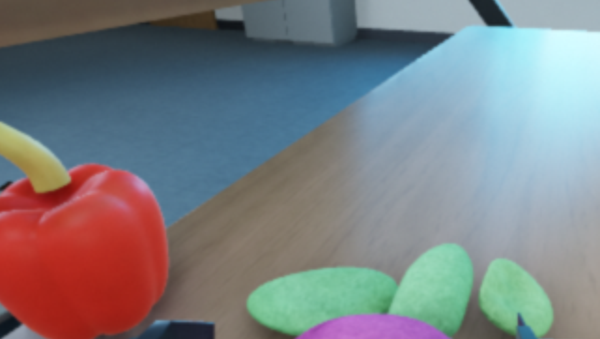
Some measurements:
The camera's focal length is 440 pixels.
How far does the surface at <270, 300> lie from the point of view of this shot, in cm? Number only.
14.8
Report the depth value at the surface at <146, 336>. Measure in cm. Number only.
7.2
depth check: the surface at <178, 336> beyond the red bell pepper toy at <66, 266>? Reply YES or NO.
NO
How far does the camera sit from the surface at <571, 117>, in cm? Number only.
27.9
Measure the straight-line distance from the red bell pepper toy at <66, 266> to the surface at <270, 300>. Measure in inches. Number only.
2.1
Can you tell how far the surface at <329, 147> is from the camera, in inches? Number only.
11.3
